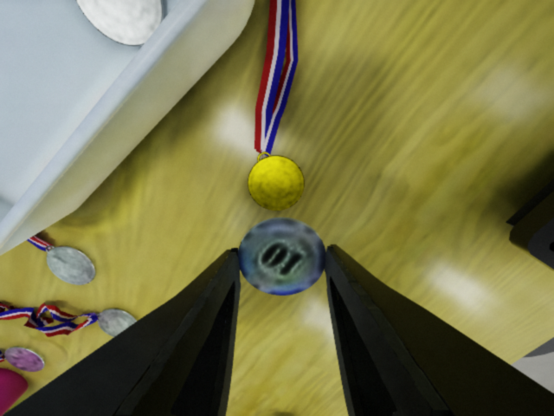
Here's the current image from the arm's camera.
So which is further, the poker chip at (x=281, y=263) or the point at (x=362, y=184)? the point at (x=362, y=184)
